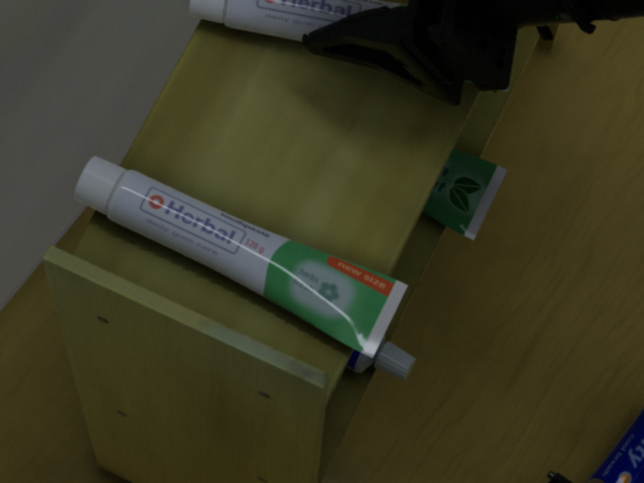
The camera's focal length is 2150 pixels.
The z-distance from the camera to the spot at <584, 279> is 1.5 meters.
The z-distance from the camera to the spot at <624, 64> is 1.5 meters.
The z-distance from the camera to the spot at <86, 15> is 1.2 meters.
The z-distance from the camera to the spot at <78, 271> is 1.0 meters.
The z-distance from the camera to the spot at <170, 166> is 1.1 meters.
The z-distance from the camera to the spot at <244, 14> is 1.1 meters.
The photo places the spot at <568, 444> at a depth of 1.4 meters.
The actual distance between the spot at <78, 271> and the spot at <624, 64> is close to 0.6 meters.
